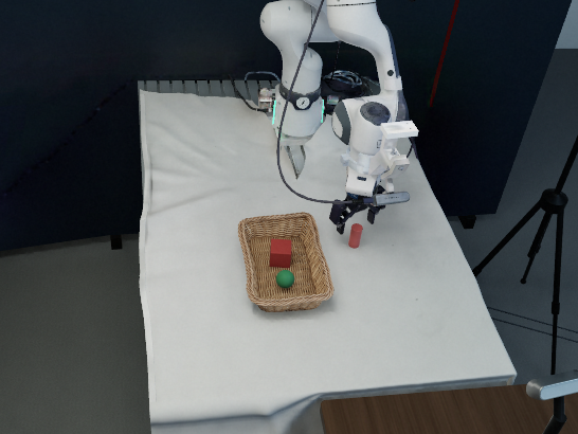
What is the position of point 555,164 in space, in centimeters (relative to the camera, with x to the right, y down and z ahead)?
(124.5, -24.5, 353.9)

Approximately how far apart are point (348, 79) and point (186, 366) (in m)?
1.265

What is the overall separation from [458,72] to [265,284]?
1248mm

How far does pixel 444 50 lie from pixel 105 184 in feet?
4.151

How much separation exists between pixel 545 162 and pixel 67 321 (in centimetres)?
226.1

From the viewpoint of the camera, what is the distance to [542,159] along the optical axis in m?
3.562

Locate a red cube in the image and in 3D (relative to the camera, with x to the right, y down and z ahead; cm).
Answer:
(281,246), at (-1.9, 7.0, 181.3)

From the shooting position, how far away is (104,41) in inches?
91.84

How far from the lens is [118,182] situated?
8.879 feet

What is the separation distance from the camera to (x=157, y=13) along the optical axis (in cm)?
229.9

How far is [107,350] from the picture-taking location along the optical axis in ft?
8.343

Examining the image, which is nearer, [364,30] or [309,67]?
[364,30]

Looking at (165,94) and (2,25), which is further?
(165,94)

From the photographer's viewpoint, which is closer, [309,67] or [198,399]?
[198,399]

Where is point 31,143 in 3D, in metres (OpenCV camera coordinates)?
(-0.847, -0.242, 2.500)

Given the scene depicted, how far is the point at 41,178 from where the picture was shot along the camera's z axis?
260.4 cm

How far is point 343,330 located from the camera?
1.721m

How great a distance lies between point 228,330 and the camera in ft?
5.557
